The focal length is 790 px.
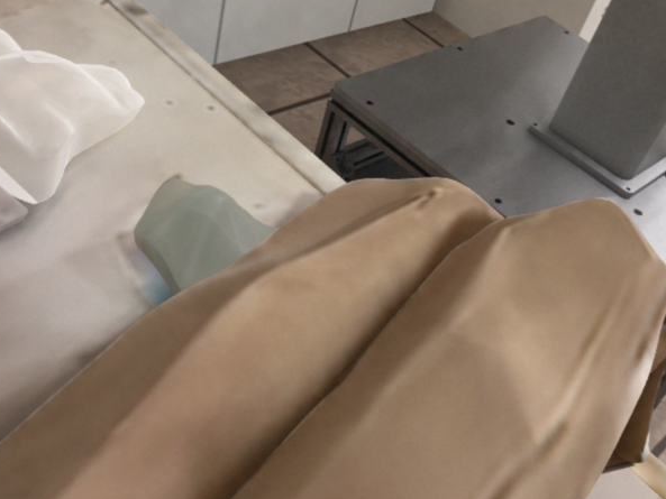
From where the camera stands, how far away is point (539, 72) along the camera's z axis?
1266mm

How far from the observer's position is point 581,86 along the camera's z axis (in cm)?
105.7

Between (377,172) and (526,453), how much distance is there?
1012 mm

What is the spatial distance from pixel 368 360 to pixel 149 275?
0.15 m

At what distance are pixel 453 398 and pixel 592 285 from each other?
0.312ft

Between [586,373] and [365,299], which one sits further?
[365,299]

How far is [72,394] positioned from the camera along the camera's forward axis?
29.5 centimetres

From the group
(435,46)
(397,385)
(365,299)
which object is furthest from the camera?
(435,46)

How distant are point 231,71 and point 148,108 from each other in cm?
121.0

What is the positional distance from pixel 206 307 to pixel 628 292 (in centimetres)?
17.0

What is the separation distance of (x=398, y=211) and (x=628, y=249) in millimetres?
102

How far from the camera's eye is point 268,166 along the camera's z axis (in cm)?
47.4

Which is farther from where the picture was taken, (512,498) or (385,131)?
(385,131)

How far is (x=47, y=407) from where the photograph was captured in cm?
29.4

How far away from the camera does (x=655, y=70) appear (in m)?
0.98

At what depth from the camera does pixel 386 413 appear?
0.26 meters

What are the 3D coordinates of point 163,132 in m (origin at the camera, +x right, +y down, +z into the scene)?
(-0.101, -0.070, 0.474)

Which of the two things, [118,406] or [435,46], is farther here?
[435,46]

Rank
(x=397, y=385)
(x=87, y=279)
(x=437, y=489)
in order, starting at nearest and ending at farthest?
(x=437, y=489)
(x=397, y=385)
(x=87, y=279)

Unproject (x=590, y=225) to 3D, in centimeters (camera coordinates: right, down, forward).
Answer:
(11.1, -1.0, 33.9)

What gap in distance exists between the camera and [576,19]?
1.80 metres

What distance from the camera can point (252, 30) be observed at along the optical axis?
5.493 feet

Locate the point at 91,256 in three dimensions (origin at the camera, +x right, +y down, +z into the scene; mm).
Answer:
(-119, 3, 391)
